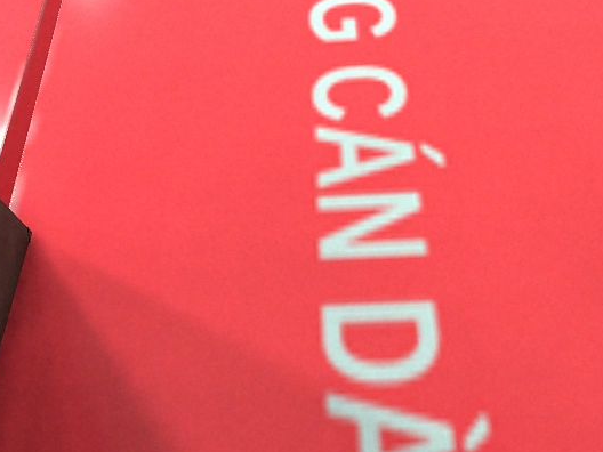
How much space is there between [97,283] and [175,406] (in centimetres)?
1.6

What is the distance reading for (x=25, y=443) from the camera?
0.229 feet

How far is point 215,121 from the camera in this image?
0.300 feet

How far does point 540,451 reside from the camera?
0.220 feet

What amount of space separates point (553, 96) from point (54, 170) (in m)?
0.06

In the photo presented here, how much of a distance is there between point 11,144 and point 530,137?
11.0 cm

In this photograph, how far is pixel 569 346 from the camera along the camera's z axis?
72 mm

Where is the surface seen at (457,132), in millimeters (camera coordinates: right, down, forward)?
(18, -10, 88)

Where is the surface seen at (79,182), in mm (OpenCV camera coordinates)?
(-25, -5, 87)

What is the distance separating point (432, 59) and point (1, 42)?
11.3 cm

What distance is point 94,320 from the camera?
77mm

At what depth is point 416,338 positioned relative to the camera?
2.90 inches

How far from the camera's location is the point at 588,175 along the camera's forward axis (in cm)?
8.4

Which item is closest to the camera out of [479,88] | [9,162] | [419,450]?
[419,450]

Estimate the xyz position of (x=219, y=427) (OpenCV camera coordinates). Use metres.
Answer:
(-0.007, 0.018, 0.070)

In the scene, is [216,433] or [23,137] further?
[23,137]

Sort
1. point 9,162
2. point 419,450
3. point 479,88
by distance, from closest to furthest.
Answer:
point 419,450, point 479,88, point 9,162

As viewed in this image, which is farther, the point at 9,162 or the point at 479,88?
the point at 9,162

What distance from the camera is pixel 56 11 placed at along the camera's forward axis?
18.5 cm

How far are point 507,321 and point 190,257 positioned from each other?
3.2 centimetres

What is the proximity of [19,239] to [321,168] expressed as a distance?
3.3 centimetres

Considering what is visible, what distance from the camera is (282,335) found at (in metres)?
0.07

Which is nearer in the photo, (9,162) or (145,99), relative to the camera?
(145,99)
